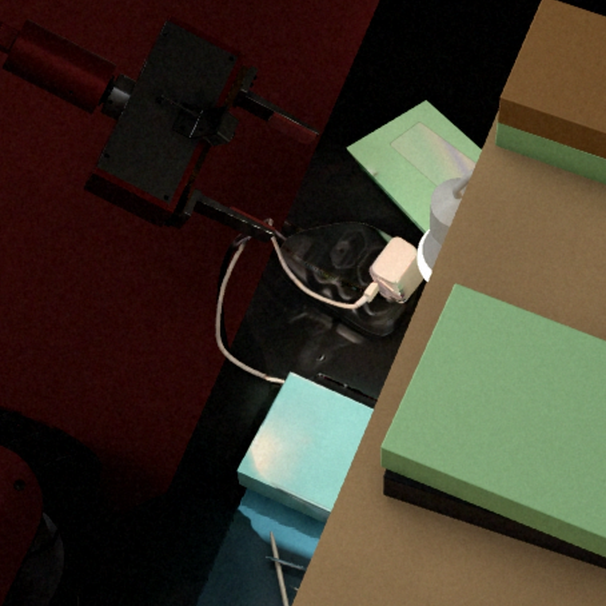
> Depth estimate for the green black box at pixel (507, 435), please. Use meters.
About 1.1m
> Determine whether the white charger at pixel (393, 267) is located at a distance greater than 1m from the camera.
Yep
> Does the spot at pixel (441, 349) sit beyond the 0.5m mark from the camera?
Yep
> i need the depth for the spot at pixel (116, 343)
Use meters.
About 2.7m
